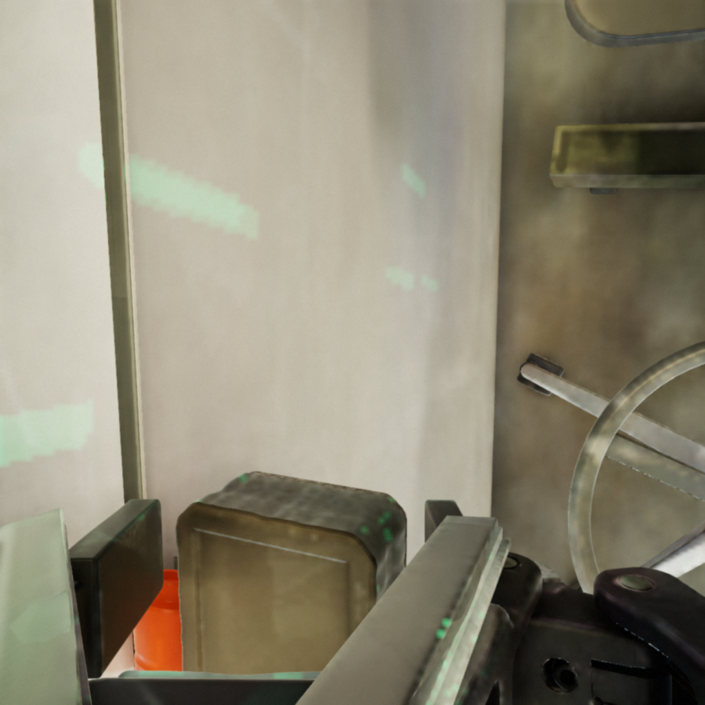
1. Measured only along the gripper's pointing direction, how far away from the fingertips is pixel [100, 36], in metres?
Approx. 0.014 m.
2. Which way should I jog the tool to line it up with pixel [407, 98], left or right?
Right, that's it.
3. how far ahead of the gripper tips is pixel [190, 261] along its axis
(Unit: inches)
Close to 1.7 in.
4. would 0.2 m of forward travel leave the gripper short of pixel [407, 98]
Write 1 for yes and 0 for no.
1
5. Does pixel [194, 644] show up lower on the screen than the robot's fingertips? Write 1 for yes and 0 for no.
1.
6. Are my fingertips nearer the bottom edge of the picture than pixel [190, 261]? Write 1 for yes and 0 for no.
1.
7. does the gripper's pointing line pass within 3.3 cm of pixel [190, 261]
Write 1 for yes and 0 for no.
0
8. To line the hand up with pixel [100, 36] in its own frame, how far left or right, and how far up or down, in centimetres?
The gripper should go 5.0 cm left and 12.4 cm up.
